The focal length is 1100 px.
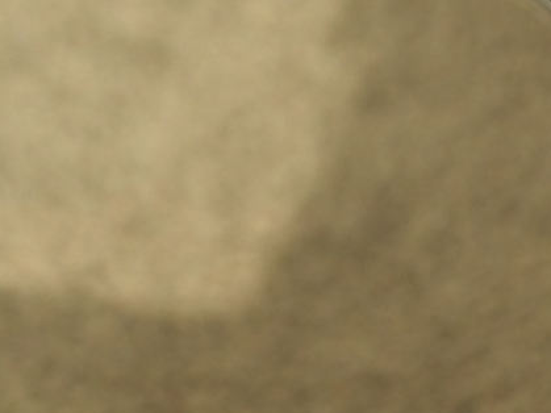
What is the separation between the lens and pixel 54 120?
0.333 ft

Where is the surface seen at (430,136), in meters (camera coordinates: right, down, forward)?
(0.015, -0.007, 0.108)

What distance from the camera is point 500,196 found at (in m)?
0.113

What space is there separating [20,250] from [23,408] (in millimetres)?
21

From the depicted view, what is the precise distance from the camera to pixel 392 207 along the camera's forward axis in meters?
0.110

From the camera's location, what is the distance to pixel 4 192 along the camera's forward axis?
104 mm

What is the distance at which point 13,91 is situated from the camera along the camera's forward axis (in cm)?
10.1

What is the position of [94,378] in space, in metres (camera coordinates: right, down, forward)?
(-0.019, 0.018, 0.115)

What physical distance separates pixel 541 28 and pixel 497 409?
44mm

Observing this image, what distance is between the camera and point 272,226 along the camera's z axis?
108 mm

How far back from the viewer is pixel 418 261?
0.113 meters

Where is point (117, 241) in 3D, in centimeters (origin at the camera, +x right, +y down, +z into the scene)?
(-1.5, 0.3, 10.7)

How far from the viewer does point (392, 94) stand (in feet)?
0.346

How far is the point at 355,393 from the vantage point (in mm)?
121

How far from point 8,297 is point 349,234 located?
35mm
